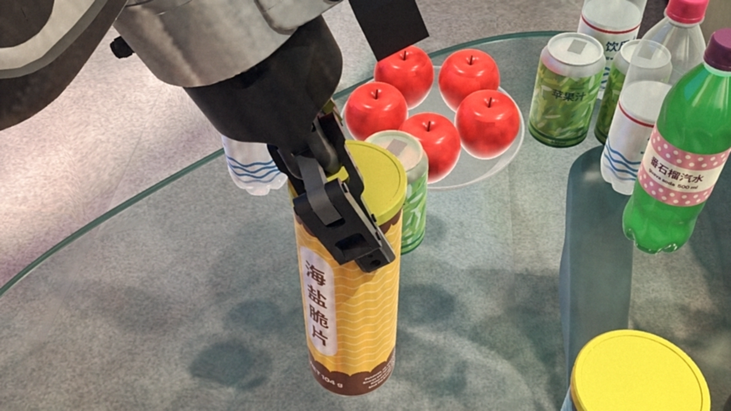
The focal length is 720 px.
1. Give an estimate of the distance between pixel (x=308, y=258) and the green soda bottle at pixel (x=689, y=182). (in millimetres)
It's about 354 mm.
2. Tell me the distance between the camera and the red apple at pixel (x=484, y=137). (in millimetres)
Maybe 739 mm.
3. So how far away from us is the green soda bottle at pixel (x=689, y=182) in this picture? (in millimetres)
About 608 mm from the camera.
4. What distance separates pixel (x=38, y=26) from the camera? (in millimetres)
It's roughly 209 mm from the lens.
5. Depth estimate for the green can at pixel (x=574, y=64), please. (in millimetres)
It's roughly 715 mm from the lens.
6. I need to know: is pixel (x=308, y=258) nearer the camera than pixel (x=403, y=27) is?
No
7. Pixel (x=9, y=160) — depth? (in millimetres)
1385 mm from the camera.
